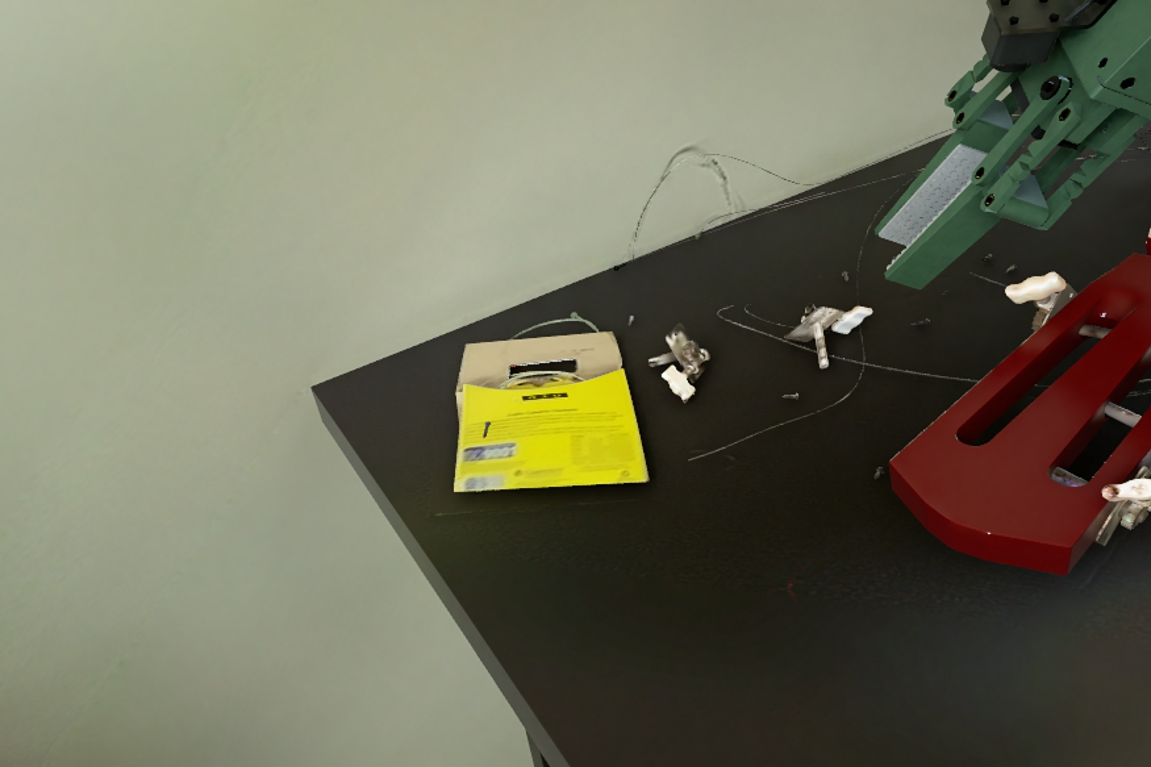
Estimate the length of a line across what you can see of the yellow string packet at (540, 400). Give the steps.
Real size ≈ 10.7 cm
Opposite edges: (457, 405), (631, 396)
Apparent size = √((631 − 457)² + (405 − 396)²) = 174 px
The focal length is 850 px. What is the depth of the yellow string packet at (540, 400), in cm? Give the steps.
Distance from the camera = focal length × real size / apparent size = 850 × 10.7 / 174 = 52.3 cm
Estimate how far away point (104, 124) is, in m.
0.478
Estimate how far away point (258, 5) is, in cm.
48.6
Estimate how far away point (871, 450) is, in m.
0.450
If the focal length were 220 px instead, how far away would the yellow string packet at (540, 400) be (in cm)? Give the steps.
Distance from the camera = focal length × real size / apparent size = 220 × 10.7 / 174 = 13.5 cm
